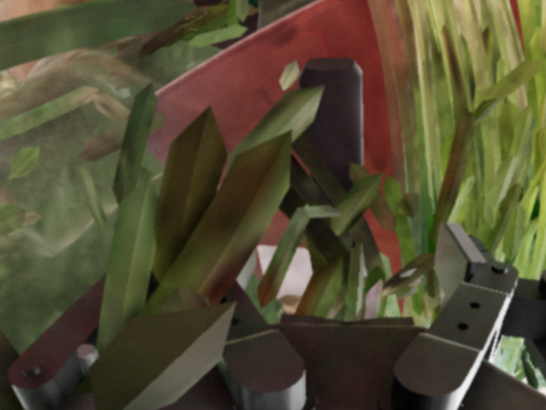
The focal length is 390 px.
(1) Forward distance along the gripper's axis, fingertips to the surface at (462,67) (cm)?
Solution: 2.9 cm
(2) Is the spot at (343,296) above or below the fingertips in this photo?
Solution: below
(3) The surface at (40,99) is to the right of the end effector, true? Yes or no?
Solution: no
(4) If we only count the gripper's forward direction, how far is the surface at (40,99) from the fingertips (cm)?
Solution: 12.3 cm
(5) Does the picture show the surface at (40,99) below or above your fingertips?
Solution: above
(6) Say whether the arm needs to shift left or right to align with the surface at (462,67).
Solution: right
